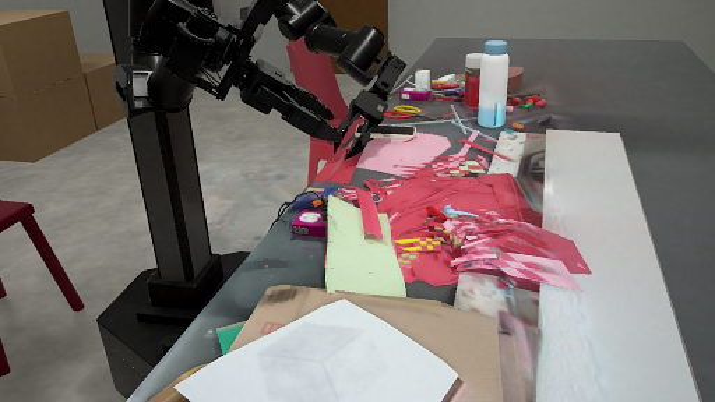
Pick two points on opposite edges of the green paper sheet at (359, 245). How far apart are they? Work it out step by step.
Physical size ≈ 12.8 cm
Edges: (327, 244), (393, 247)
Apparent size = √((393 − 327)² + (247 − 244)²) = 66 px
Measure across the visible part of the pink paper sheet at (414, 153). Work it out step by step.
Physical size ≈ 24.3 cm
Edges: (359, 161), (448, 149)
Apparent size = √((448 − 359)² + (161 − 149)²) = 90 px
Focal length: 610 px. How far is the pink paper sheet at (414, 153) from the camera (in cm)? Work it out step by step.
Depth = focal length × physical size ÷ apparent size = 610 × 24.3 ÷ 90 = 164.7 cm
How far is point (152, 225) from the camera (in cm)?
157.9
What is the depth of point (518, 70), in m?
2.154
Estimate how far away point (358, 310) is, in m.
0.915
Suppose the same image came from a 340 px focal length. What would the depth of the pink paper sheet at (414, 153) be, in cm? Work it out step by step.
Depth = focal length × physical size ÷ apparent size = 340 × 24.3 ÷ 90 = 91.8 cm
